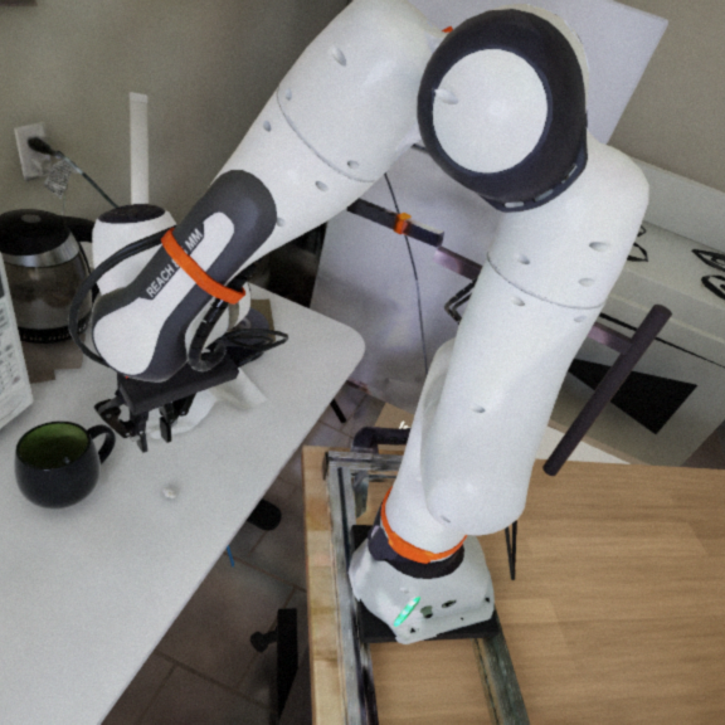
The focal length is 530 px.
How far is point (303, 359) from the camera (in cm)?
117.9
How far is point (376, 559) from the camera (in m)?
0.693
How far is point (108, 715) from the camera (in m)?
1.214
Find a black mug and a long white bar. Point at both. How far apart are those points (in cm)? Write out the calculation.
Black mug: pixel (45, 461), depth ≈ 80.0 cm
Long white bar: pixel (142, 140), depth ≈ 107.4 cm
Offset across the image ≈ 60.1 cm
Depth offset = 107.4 - 80.0 = 27.4 cm
Total distance = √(offset across the image² + depth offset²) = √(60.1² + 27.4²) = 66.1 cm
